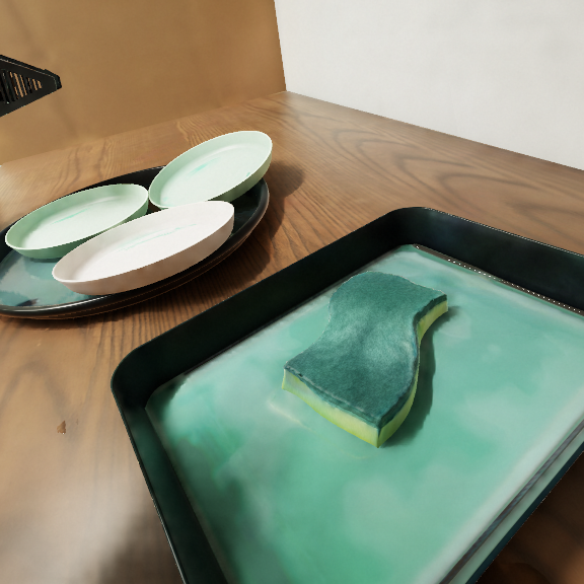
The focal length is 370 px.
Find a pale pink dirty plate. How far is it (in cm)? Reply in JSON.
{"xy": [99, 257], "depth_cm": 41.6}
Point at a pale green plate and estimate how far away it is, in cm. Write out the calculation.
Position in the image: (45, 233)
Endpoints: (15, 250), (141, 186)
Span in pixels = sqrt((141 - 15)^2 + (250 - 186)^2) = 141 px
Real span ≈ 18.7 cm
Distance = focal length * real span / span in pixels = 370 * 18.7 / 141 = 49.1 cm
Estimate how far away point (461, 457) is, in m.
0.174
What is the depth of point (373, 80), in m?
0.694
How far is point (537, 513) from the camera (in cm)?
16.2
